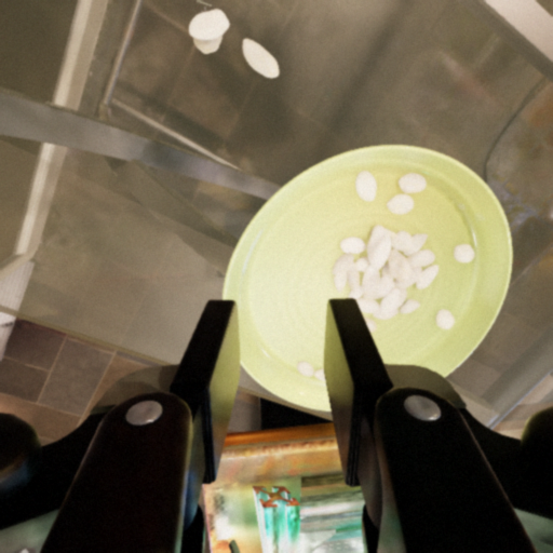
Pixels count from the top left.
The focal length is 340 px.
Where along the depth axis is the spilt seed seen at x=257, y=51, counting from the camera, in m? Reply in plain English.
The distance from the camera to the spilt seed seen at x=257, y=51 is 0.17 m.
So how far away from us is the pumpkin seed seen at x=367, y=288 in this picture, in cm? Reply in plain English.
Measured from the camera, the pumpkin seed seen at x=367, y=288 is 23 cm away.
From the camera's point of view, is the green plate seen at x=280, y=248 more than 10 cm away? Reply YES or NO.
YES
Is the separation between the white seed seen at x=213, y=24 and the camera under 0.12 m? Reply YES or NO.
NO
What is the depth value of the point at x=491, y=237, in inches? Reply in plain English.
The z-distance from the camera to the point at x=491, y=237 is 8 in.
